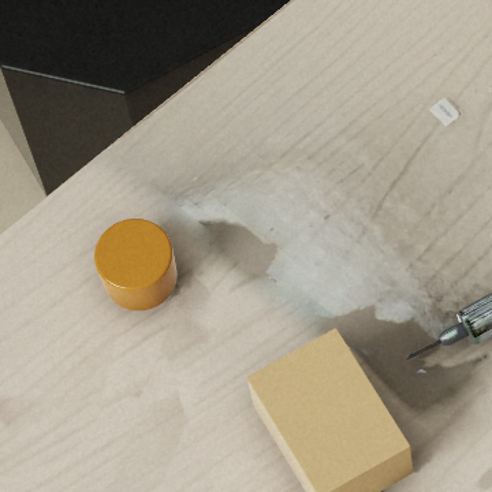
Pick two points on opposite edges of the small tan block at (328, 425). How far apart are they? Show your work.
Physical size ≈ 5.1 cm
Edge pixels: (283, 453), (378, 395)
Apparent size = √((378 − 283)² + (453 − 395)²) = 111 px
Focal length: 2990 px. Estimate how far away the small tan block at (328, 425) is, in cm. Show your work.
Depth = focal length × physical size / apparent size = 2990 × 5.1 / 111 = 137.4 cm
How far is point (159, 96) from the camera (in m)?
2.006
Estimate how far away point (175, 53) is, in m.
1.989
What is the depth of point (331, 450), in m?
1.306
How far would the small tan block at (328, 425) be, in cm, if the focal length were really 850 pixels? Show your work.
Depth = focal length × physical size / apparent size = 850 × 5.1 / 111 = 39.1 cm
